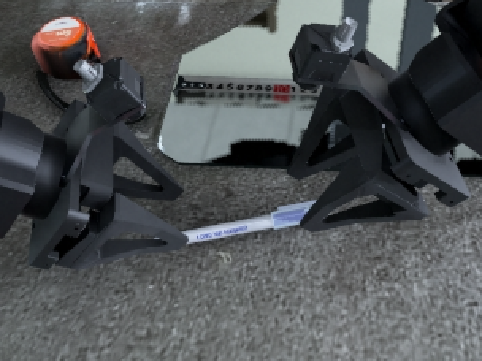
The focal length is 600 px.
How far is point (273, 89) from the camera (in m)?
0.554
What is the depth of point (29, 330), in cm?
44.6
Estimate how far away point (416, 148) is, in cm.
34.7
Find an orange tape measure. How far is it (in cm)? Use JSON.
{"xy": [70, 34], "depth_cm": 59.7}
